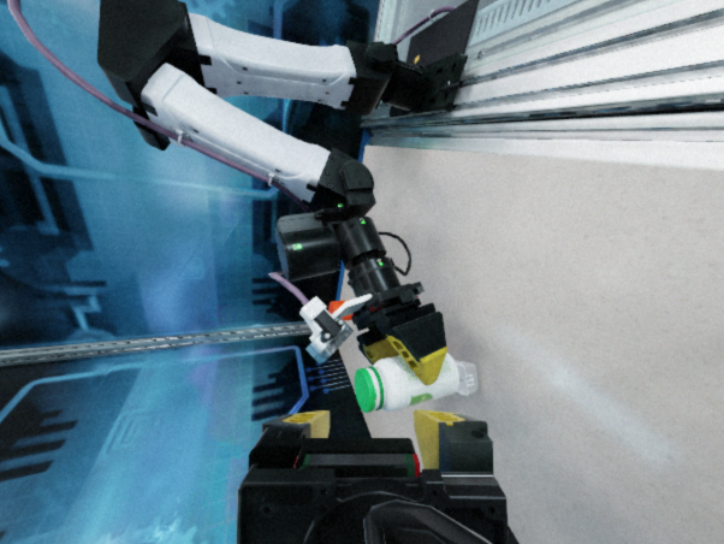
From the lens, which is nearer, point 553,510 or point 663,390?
point 663,390

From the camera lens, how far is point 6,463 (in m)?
0.499

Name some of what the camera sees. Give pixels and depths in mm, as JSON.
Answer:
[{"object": "white pill bottle", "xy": [377, 386], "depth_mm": 226}]

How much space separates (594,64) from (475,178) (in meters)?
0.142

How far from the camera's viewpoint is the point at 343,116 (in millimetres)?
688

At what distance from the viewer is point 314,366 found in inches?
32.74

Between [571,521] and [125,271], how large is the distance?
3.280 feet

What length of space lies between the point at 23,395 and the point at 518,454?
107.4cm

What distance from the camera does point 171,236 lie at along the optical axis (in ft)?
2.232

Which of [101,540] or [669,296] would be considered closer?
[669,296]

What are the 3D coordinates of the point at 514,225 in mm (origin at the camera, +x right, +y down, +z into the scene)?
(181, -55, 280)

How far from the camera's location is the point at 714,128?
16.4cm

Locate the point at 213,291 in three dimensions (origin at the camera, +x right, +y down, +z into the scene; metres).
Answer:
(-0.480, 0.063, 0.791)

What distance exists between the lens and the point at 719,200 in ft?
0.497

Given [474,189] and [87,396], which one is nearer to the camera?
[474,189]

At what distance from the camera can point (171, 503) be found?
483 mm

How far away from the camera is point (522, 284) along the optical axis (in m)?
0.271

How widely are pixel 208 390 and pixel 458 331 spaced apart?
2.358 feet
